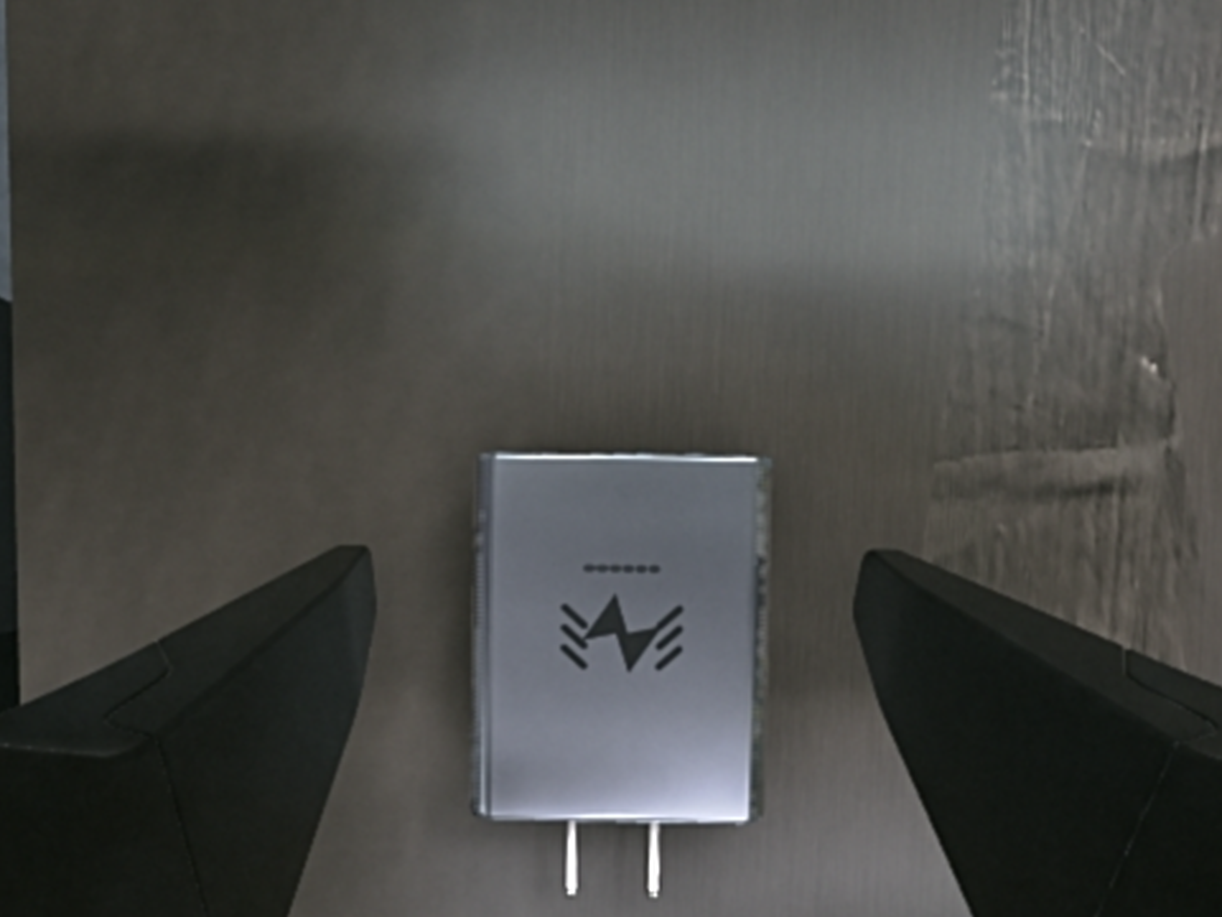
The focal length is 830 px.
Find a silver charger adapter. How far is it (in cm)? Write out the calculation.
Pixel: (653, 645)
Endpoints: (621, 454), (621, 820)
Apparent span = 820 − 454 = 366 px
True span ≈ 5.1 cm
Depth = focal length × true span / apparent span = 830 × 5.1 / 366 = 11.6 cm
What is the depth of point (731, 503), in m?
0.115
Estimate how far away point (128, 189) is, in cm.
14.2
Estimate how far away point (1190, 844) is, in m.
0.060
